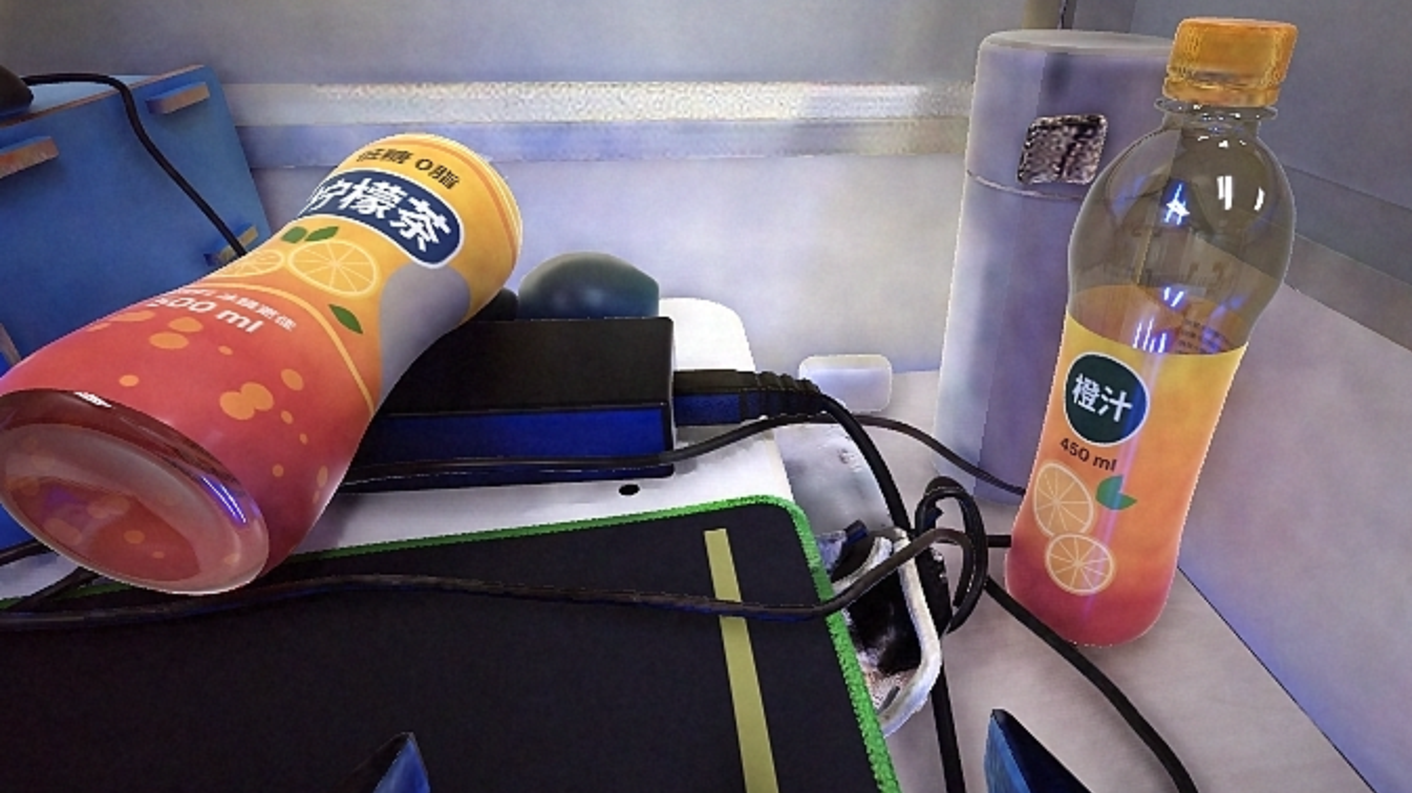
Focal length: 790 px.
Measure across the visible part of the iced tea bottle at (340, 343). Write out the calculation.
True size: about 17.6 cm
Endpoints: (33, 535), (522, 231)
Size in the image = sqrt((522 - 33)^2 + (535 - 231)^2) = 576 px
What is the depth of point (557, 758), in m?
0.186
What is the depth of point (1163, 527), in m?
0.281
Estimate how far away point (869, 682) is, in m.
0.268
